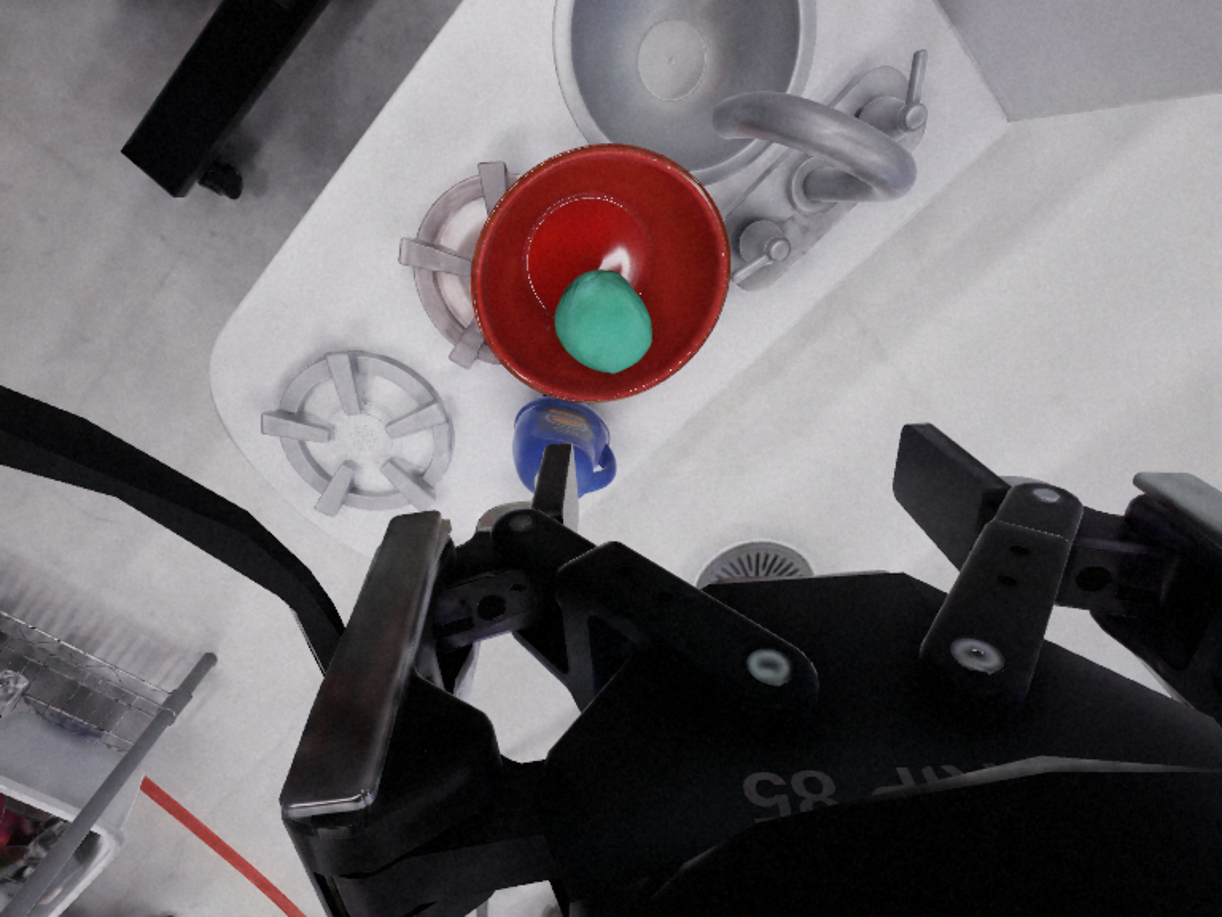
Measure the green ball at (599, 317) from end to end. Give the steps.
Physical size ≈ 6.5 cm
Endpoints: (568, 286), (641, 359)
Size in the image = √((641 − 568)² + (359 − 286)²) = 103 px
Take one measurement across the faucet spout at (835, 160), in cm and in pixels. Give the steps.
Physical size ≈ 10.0 cm
Endpoints: (719, 102), (905, 195)
Size in the image = √((905 − 719)² + (195 − 102)²) = 208 px
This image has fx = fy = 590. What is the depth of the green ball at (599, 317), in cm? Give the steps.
Distance from the camera = focal length × physical size ÷ size in the image = 590 × 6.5 ÷ 103 = 37.2 cm
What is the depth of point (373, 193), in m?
0.398
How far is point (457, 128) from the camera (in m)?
0.384
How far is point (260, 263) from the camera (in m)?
0.822
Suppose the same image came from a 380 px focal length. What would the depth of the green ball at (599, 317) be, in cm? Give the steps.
Distance from the camera = focal length × physical size ÷ size in the image = 380 × 6.5 ÷ 103 = 24.0 cm
